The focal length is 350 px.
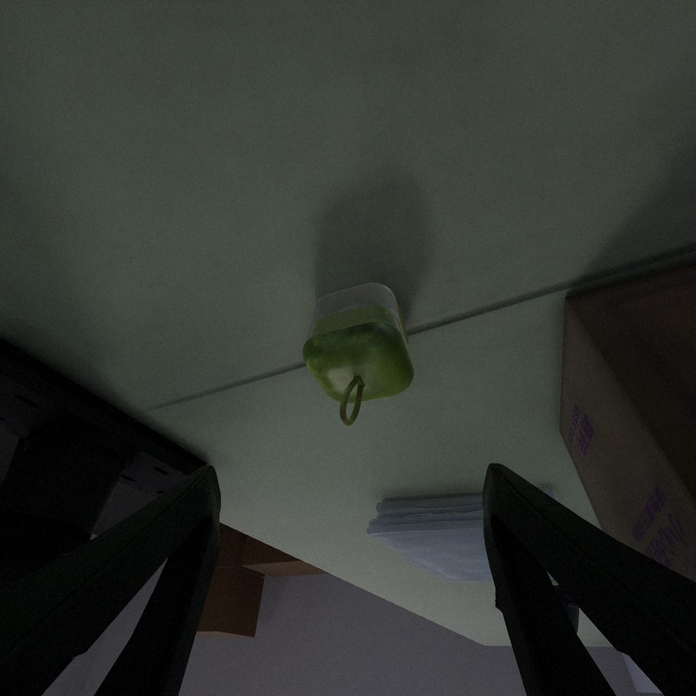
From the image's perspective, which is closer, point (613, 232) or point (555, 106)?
point (555, 106)

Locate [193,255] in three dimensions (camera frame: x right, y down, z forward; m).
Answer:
(-0.073, -0.044, 0.165)

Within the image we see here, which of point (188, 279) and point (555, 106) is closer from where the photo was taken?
point (555, 106)

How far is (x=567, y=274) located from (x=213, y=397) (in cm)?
22.8

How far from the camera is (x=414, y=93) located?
0.117m

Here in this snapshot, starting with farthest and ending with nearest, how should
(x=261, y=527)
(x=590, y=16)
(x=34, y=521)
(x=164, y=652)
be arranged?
(x=261, y=527), (x=34, y=521), (x=590, y=16), (x=164, y=652)

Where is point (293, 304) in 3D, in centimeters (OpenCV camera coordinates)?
(-2.9, -2.3, 18.5)

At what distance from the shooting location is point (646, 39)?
105 mm

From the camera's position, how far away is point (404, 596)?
80.8 centimetres

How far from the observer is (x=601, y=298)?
0.166m

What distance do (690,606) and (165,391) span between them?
26.5 cm

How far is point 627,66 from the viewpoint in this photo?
110mm

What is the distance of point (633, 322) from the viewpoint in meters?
0.151

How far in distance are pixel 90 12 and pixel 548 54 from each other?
140mm

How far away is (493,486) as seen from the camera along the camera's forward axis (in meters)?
0.089

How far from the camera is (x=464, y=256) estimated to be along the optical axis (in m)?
0.161

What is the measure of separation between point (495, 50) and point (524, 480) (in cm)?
12.6

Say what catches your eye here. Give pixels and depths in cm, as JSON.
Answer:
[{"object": "green case", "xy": [374, 349], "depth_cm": 14.4}]
